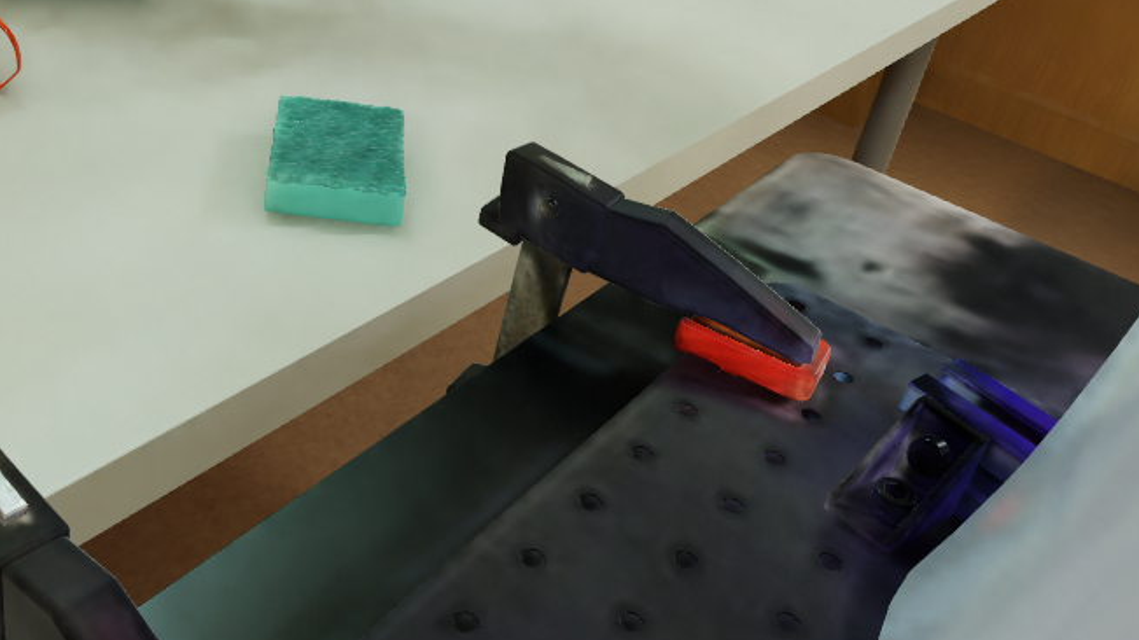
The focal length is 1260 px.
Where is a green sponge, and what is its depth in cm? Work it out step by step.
Pixel: (354, 184)
Edge pixels: (271, 152), (403, 167)
Apparent span = sqrt((403 - 271)^2 + (167 - 152)^2) = 133 px
Actual span ≈ 5.9 cm
Depth = focal length * actual span / apparent span = 1260 * 5.9 / 133 = 55.9 cm
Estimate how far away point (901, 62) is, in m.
1.348
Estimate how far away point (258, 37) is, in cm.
70.8
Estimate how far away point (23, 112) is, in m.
0.586
